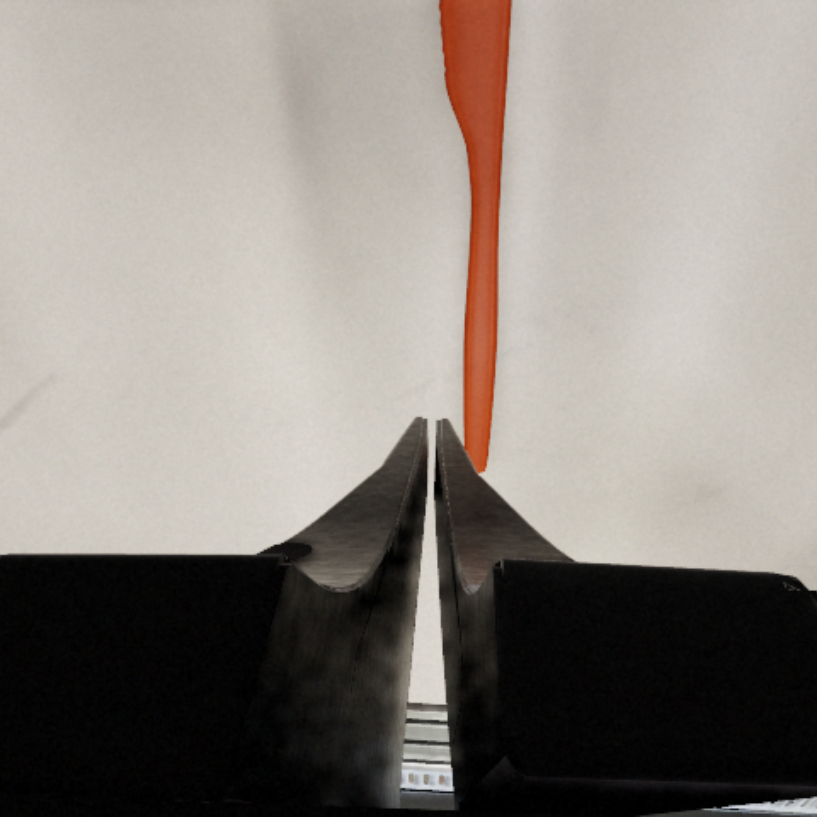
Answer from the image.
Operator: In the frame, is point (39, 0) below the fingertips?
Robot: No.
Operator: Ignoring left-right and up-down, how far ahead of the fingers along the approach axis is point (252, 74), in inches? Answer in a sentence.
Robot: In the pointing direction, the distance still to close between the jaws and point (252, 74) is 3.4 in.
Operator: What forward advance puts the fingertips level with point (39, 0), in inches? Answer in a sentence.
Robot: Measured along the approach axis, the fingertips are short of point (39, 0) by 3.6 in.
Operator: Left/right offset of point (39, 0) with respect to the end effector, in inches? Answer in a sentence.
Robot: Compared with the fingertips, point (39, 0) sits off to the side by 4.1 in left.
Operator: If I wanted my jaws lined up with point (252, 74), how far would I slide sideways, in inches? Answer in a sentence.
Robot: Measured left/right from the fingertips, point (252, 74) sits 2.0 in left.
